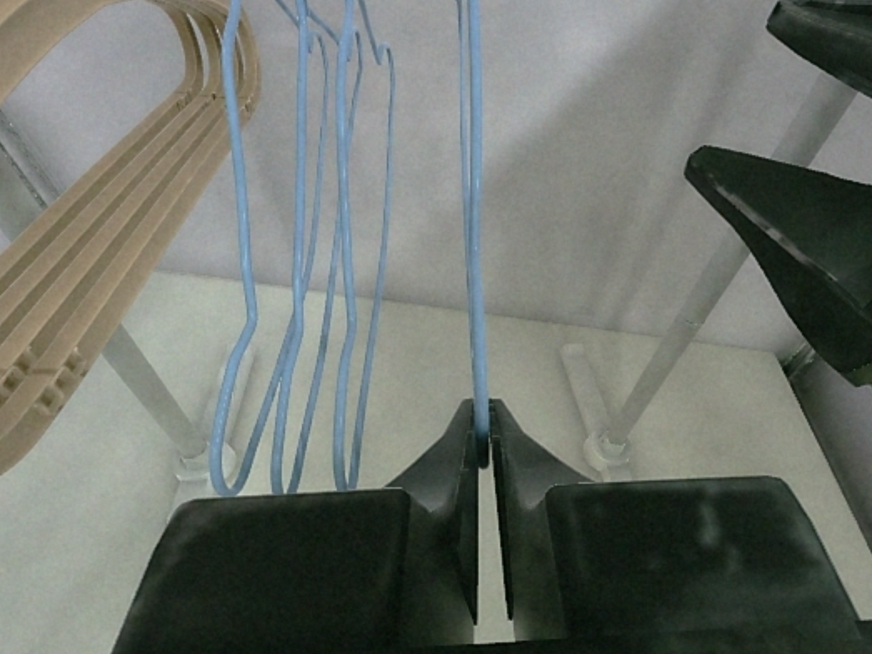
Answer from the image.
closest to claw, the clothes rack at (602,456) or the beige hanger at (15,35) ... beige hanger
